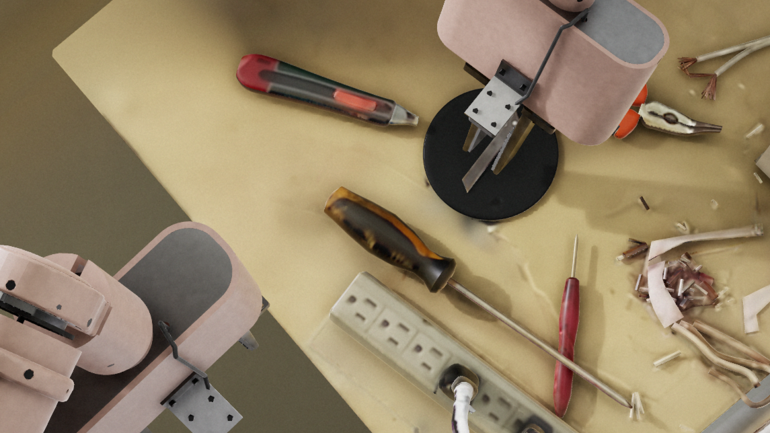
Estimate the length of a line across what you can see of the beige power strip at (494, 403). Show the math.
Real size ≈ 4.8 cm
Opposite edges: (474, 431), (512, 381)
Apparent size = √((512 − 474)² + (431 − 381)²) = 63 px
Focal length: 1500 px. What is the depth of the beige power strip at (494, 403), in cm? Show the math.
Distance from the camera = focal length × real size / apparent size = 1500 × 4.8 / 63 = 114.3 cm
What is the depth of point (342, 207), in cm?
115.8
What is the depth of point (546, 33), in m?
0.99
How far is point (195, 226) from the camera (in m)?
0.81
